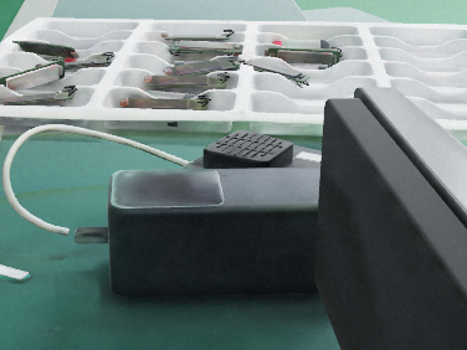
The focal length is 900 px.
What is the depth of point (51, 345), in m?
0.42
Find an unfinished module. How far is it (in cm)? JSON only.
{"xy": [1, 102], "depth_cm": 71.0}
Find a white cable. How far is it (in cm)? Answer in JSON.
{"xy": [6, 175], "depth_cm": 47.8}
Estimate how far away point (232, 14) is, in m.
1.07
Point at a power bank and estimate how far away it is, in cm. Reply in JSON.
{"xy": [203, 212], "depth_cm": 43.9}
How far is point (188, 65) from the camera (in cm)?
78.9
